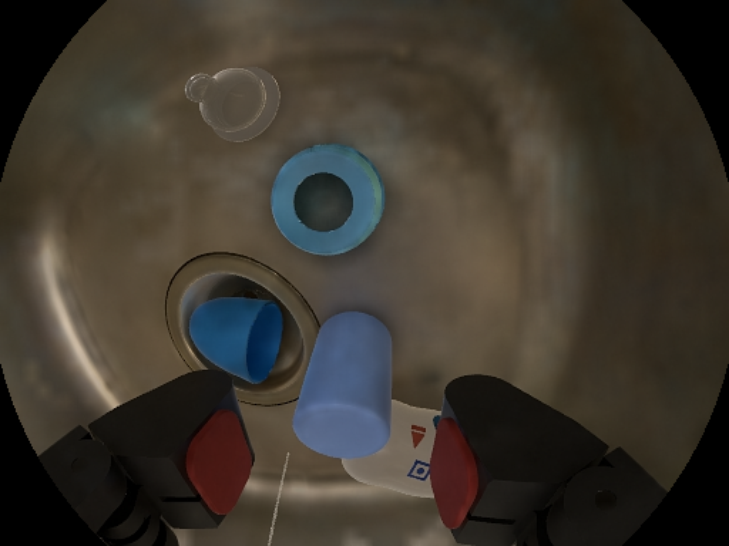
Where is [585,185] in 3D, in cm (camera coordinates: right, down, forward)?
(9.8, -3.9, 8.0)

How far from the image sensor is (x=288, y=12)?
0.068 meters

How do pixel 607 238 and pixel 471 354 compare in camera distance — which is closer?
pixel 607 238

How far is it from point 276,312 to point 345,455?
106 mm

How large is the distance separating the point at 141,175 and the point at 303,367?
0.158 m

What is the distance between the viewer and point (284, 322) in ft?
0.583

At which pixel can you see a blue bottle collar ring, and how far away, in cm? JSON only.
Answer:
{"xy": [369, 209], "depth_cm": 9.6}

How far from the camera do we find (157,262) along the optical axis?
5.00 inches

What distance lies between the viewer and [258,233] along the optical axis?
0.123 metres

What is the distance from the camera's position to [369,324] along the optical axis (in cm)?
12.5

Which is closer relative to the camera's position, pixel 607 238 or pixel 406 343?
pixel 607 238

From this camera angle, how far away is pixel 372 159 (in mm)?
110

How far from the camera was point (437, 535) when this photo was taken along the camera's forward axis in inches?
4.70

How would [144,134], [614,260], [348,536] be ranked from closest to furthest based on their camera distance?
[614,260] → [144,134] → [348,536]

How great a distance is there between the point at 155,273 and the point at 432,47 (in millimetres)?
202

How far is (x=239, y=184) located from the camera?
0.113m

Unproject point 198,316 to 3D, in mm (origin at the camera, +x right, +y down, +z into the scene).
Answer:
(-100, 26, 133)

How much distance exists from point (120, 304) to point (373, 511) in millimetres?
266
